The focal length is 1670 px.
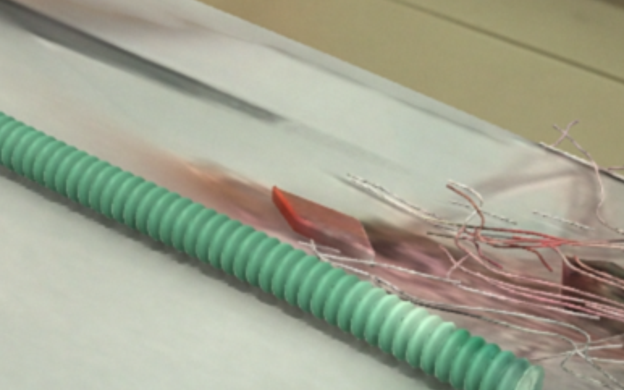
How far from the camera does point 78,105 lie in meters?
0.851

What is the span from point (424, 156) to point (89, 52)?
200mm

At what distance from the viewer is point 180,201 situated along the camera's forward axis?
0.738 m

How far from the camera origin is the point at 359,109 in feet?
2.822

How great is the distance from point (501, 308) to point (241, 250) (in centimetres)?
11.5

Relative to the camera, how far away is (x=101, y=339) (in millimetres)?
690

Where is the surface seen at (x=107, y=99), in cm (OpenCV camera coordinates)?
(-10.5, -4.9, 85.8)

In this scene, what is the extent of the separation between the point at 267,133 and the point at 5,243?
0.155 meters

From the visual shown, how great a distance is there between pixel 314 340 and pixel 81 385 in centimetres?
9.9

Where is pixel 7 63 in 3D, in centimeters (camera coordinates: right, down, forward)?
(-16.3, -7.0, 88.6)

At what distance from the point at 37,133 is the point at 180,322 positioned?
13.8 cm

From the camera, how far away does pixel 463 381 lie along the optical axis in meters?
0.663

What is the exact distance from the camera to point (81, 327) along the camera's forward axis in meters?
0.696

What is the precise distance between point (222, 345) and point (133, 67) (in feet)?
0.802

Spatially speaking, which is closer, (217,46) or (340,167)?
(340,167)

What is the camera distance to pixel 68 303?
710mm

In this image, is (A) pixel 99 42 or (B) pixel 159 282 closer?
(B) pixel 159 282

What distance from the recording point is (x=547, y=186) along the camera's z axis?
0.804 m

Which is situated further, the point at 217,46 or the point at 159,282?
the point at 217,46

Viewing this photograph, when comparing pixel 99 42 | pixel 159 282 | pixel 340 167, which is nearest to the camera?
pixel 159 282

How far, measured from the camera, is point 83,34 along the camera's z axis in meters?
0.918

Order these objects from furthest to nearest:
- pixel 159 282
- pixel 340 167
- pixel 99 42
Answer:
pixel 99 42 > pixel 340 167 > pixel 159 282

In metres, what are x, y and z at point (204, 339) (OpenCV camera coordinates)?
(-0.045, 0.060, 0.693)
